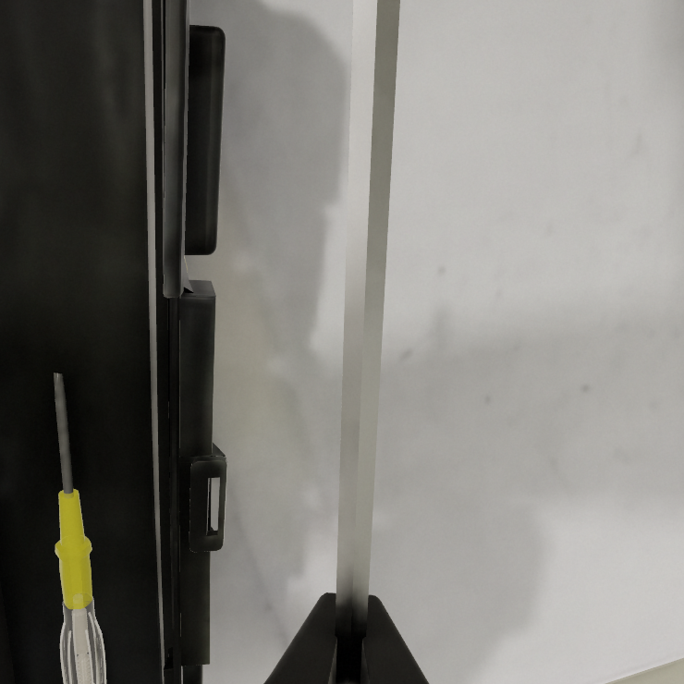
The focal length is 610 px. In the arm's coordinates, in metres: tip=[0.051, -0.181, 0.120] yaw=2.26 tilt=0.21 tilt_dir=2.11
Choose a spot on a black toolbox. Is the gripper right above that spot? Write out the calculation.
Black toolbox: at (201, 164)
Spot straight below the gripper: (273, 311)
Gap right in the picture ≈ -0.025 m
Gap up in the picture ≈ 0.072 m
Picture right, in the arm's axes = (cos(yaw), sin(yaw)) = (cos(2.26), sin(2.26)) = (-0.636, 0.772)
Picture up, in the arm's axes = (-sin(yaw), cos(yaw)) = (-0.772, -0.636)
Move = gap right · picture right + gap up · picture up = -0.025 · (-0.636, 0.772) + 0.072 · (-0.772, -0.636) = (-0.040, -0.065) m
Goal = tip + move = (0.051, -0.181) + (-0.040, -0.065) = (0.011, -0.246) m
Length of the move = √((-0.040)² + (-0.065)²) = 0.076 m
Lined up (within 0.02 m)? 0.076 ≥ 0.02, so no
